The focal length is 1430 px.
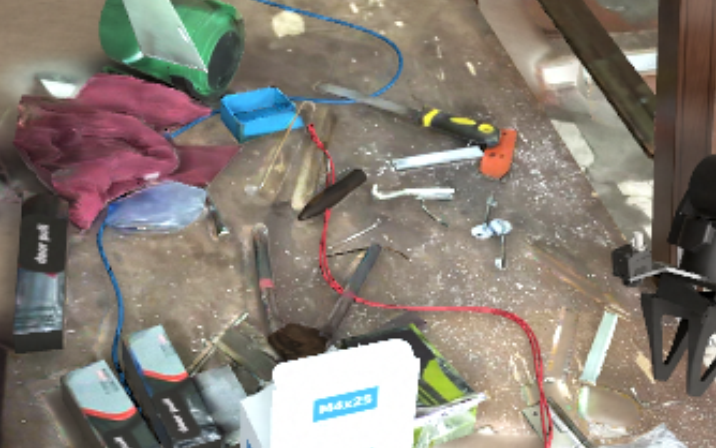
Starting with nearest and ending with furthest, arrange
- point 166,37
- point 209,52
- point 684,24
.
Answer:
point 684,24 → point 166,37 → point 209,52

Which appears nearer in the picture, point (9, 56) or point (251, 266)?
point (251, 266)

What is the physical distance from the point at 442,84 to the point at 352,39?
0.528ft

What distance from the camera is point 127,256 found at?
59.47 inches

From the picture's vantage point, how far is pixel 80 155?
157.7 centimetres

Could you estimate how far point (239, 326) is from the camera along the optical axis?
141.7cm

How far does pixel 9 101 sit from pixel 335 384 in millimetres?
790

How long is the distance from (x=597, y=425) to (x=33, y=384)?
0.531 metres

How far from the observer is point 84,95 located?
174.5 cm

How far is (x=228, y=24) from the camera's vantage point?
1.752 metres

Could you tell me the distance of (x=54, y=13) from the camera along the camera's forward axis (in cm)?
194.4

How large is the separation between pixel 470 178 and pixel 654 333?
441 millimetres

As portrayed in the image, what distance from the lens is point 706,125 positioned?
1371 millimetres

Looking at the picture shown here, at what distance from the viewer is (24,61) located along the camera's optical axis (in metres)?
1.835

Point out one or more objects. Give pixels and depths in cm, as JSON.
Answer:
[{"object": "maroon cloth", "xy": [138, 148], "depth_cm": 163.1}, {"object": "small plastic bag", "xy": [146, 211], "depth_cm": 154.3}, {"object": "small blue open box", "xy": [245, 127], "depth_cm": 169.2}, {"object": "pale strip", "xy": [590, 369], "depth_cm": 139.4}, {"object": "white cardboard screw box", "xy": [320, 414], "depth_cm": 114.9}]

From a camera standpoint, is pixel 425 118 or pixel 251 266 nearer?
pixel 251 266

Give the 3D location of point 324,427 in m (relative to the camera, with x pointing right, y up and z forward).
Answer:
(-0.027, -0.166, 1.159)

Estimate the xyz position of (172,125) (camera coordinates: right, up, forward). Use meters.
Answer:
(-0.224, 0.119, 1.720)
